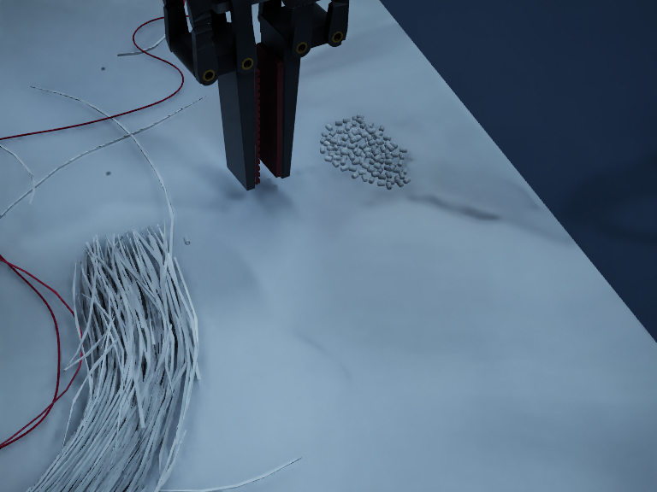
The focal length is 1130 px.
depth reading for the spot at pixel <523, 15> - 1.83 meters.
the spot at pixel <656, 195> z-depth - 1.51 meters.
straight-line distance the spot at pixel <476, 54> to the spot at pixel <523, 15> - 0.15 meters.
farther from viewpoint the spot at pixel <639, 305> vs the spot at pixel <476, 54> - The spot at pixel <476, 54>.
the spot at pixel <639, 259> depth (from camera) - 1.42 meters.
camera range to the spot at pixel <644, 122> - 1.63 meters.
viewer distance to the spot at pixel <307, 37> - 0.52 meters.
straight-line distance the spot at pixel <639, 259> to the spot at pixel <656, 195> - 0.14 meters.
